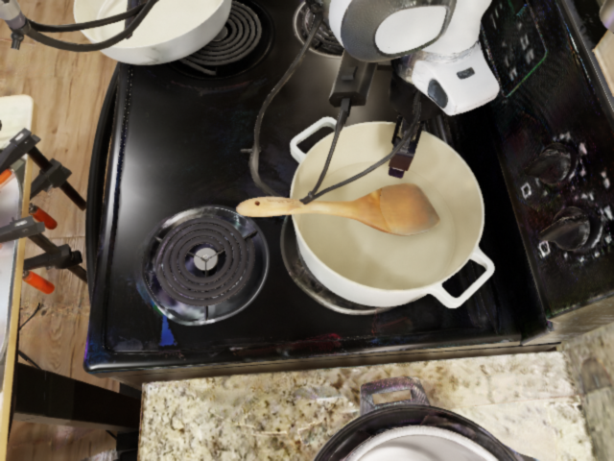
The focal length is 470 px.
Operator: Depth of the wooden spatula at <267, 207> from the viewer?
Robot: 555 mm
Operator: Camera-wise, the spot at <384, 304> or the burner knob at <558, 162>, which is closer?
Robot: the burner knob at <558, 162>
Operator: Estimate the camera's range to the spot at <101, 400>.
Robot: 1080 mm
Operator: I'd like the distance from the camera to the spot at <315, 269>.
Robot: 603 mm
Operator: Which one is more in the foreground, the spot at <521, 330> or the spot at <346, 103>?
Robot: the spot at <346, 103>
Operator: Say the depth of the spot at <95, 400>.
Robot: 1048 mm
